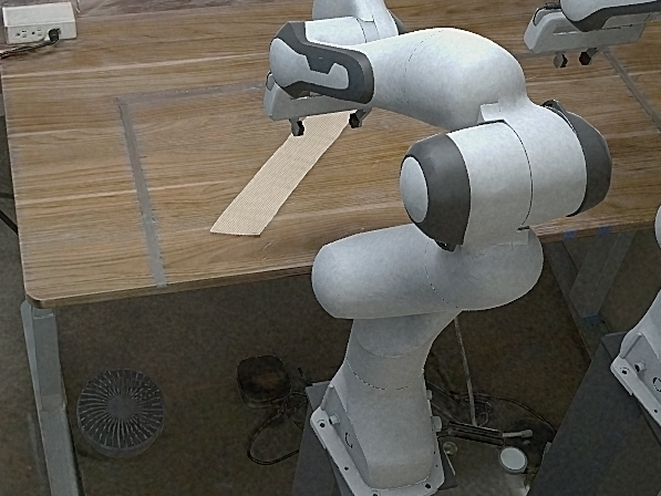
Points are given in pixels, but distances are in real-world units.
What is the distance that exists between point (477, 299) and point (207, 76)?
1127 mm

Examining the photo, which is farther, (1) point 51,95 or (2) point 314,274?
(1) point 51,95

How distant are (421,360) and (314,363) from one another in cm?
130.8

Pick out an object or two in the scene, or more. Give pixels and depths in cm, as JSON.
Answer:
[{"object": "beige cloth strip", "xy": [302, 157], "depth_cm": 205.7}, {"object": "white power outlet box", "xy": [33, 30], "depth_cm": 216.2}, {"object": "floor fan", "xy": [121, 427], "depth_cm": 256.8}]

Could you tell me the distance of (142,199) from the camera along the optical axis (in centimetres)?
193.6

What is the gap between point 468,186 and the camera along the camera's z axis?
3.570ft

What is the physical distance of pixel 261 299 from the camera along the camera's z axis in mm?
2946

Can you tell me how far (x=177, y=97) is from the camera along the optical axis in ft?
6.98

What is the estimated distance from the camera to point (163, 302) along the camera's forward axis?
9.500 ft

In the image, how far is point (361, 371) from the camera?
155.6cm

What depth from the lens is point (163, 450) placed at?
102.67 inches

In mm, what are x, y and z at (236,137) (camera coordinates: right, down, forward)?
(-176, -206, 2073)

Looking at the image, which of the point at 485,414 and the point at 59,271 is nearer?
the point at 59,271

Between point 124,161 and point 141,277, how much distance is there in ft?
0.91

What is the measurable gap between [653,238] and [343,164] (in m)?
1.02

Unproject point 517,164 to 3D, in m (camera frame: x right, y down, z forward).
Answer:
(0.182, -0.082, 1.101)

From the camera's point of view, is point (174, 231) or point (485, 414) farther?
point (485, 414)

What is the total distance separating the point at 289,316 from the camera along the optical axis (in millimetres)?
2921
